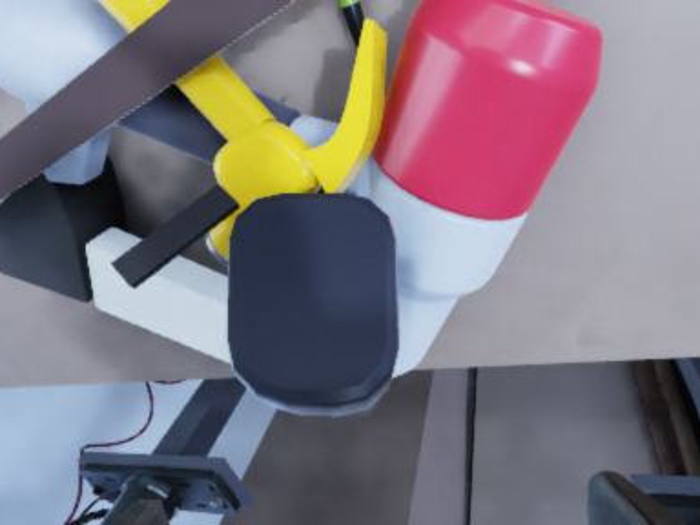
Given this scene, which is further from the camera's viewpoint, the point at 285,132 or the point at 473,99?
the point at 285,132

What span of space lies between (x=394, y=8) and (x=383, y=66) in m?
0.05

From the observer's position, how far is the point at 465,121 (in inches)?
6.09

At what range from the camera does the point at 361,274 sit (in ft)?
0.51

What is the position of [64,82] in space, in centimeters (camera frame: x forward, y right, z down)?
(20.5, -12.4, -7.8)

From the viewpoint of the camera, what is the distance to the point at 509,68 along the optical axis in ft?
0.47

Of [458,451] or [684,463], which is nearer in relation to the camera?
[684,463]

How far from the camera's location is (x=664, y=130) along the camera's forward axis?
0.673 ft

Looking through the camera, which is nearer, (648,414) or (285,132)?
(285,132)

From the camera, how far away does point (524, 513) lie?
952 millimetres

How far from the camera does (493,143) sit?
0.512ft

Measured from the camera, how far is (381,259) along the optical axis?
0.518 feet

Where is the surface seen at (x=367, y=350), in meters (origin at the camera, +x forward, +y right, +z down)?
(0.146, 0.006, 0.028)

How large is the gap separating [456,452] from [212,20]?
106.2 centimetres

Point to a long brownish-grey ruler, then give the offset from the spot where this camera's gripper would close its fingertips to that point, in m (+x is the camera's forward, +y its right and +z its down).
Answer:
(99, 106), offset (0.111, -0.116, -0.119)

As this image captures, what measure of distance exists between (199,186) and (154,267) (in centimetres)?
14.6

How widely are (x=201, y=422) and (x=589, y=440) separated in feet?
2.83

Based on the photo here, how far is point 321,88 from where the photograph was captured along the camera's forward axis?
0.24 m
